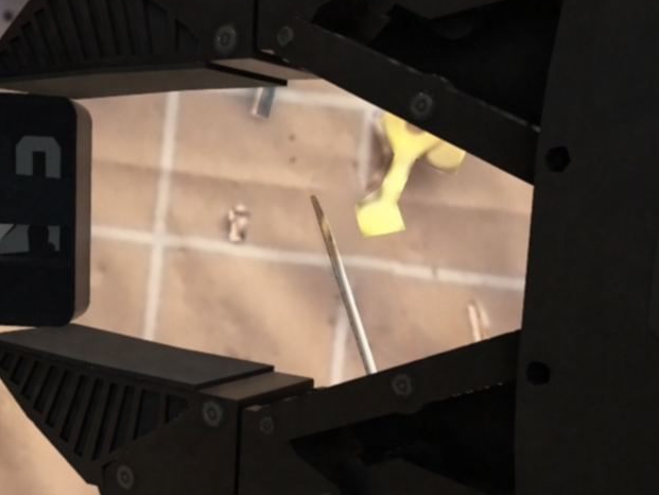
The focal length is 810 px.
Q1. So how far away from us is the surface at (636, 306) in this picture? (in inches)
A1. 3.5 in, roughly.

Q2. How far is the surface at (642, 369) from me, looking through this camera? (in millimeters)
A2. Close to 90 mm.

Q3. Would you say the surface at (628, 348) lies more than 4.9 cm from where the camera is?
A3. Yes

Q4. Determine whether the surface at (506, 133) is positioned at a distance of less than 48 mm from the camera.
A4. No

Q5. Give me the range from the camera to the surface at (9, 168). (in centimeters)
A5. The camera is 19.5 cm from the surface at (9, 168).

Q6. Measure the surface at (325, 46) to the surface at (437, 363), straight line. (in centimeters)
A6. Around 5.1 cm.

